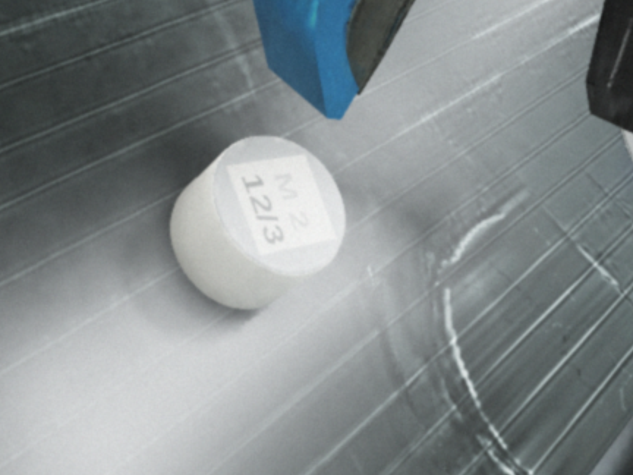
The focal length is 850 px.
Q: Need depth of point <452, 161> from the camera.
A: approximately 29.9 cm
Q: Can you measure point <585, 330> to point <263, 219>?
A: approximately 14.4 cm
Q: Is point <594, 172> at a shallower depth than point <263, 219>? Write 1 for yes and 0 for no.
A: 0
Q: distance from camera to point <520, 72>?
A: approximately 33.9 cm
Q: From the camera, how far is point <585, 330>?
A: approximately 30.3 cm
